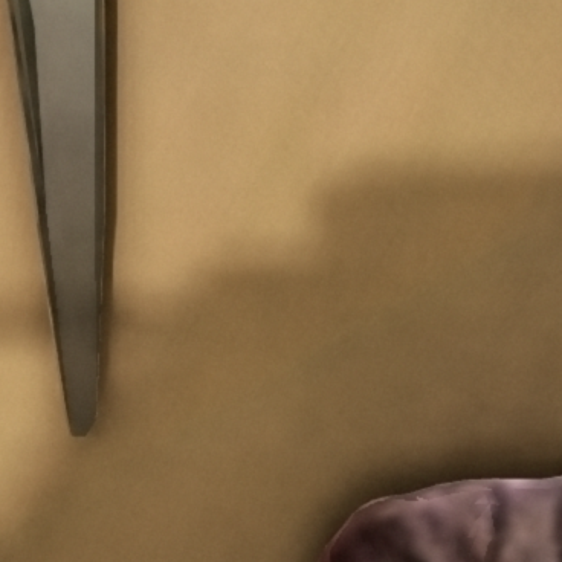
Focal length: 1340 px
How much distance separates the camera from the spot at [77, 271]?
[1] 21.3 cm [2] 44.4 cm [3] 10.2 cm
[1] 21.3 cm
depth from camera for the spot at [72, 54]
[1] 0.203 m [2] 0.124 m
[1] 0.203 m
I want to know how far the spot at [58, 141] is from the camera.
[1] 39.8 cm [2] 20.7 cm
[2] 20.7 cm
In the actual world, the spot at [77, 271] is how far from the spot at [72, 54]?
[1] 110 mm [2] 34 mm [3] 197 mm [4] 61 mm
[2] 34 mm
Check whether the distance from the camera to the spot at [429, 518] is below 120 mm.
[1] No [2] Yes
[1] No
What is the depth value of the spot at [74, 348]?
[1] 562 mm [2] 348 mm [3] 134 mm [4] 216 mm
[4] 216 mm
